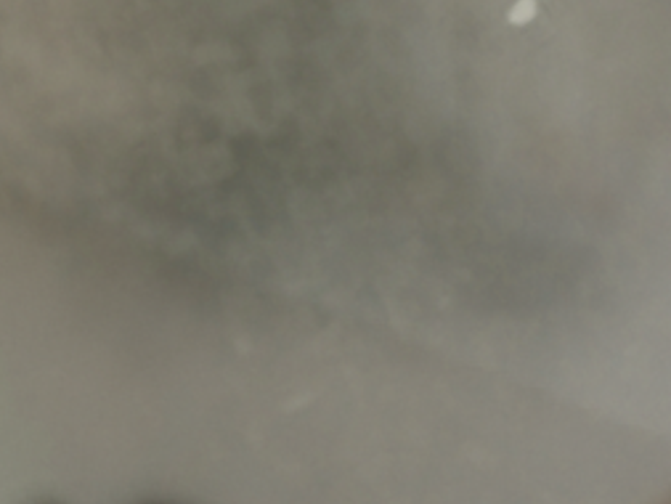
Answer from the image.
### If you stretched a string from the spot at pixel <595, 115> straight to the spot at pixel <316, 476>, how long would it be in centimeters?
Roughly 9.8 centimeters

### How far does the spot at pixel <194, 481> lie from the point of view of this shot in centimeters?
Roughly 44.0 centimeters

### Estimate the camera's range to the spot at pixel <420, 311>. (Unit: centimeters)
Roughly 43.8 centimeters

